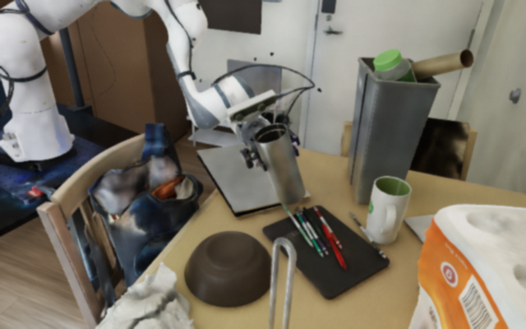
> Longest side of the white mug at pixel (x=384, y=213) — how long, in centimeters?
16.4 cm.
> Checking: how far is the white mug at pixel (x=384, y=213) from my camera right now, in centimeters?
86.8 cm.
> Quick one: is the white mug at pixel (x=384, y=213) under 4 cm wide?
No.
